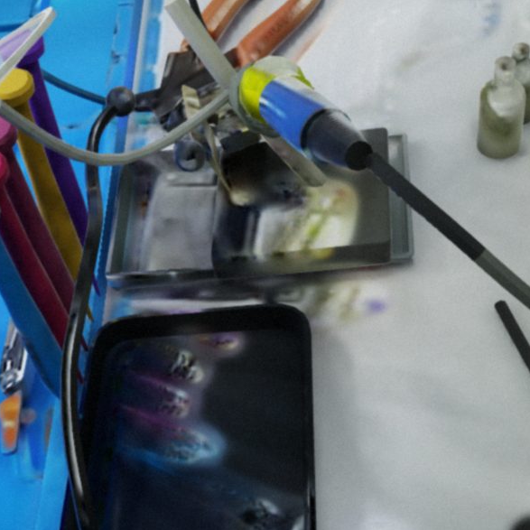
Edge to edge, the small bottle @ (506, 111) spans 2 cm.
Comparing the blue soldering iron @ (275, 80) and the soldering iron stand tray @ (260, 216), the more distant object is the soldering iron stand tray.
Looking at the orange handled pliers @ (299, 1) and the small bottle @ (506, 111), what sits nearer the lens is the small bottle.
